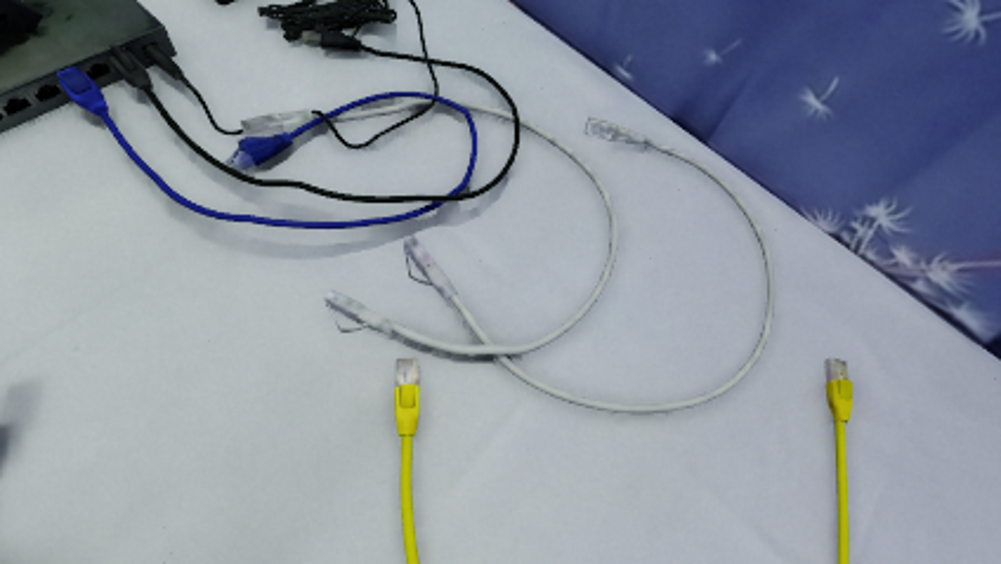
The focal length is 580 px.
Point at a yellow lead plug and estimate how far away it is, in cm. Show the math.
Pixel: (409, 407)
Endpoints: (407, 358), (407, 436)
Size in pixels = 436 - 358 = 78 px
Physical size: about 3.9 cm
Distance = focal length * physical size / size in pixels = 580 * 3.9 / 78 = 29.0 cm
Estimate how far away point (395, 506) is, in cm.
27.9
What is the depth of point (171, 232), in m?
0.32
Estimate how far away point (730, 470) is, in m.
0.33
